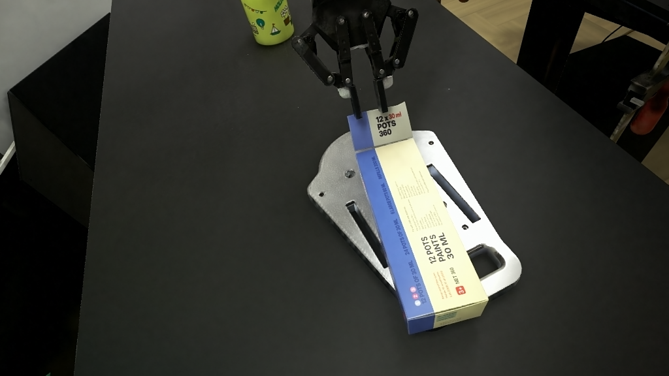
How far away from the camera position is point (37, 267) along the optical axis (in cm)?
102.8

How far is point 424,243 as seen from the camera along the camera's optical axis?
1.167ft

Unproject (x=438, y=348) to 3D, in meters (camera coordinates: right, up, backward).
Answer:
(0.101, -0.156, -0.357)

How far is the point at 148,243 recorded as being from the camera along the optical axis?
0.494 meters

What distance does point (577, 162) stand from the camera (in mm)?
460

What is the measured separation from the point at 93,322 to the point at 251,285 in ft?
0.633

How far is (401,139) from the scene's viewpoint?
1.450 feet

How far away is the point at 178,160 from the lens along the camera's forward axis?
0.583m

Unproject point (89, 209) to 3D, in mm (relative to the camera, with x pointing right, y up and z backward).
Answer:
(-727, -63, -1096)

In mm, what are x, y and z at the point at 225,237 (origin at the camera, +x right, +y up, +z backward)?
(-141, -64, -479)

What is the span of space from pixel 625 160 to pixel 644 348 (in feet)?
0.746

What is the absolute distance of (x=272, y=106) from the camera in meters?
0.627

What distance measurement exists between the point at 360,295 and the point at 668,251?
319 mm

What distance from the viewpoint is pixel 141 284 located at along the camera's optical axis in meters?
0.457

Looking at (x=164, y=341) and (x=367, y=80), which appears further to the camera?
(x=367, y=80)

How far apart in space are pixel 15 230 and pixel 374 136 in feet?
3.582

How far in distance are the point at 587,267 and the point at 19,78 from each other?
1469 mm

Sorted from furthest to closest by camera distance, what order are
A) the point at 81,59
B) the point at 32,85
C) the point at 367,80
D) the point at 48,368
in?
the point at 81,59 > the point at 32,85 > the point at 48,368 > the point at 367,80

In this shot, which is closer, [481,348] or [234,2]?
[481,348]

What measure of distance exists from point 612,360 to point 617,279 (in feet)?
0.268

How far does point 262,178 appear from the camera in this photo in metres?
0.530

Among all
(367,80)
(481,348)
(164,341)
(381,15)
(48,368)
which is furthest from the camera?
(48,368)

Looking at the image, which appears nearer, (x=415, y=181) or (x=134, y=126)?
(x=415, y=181)
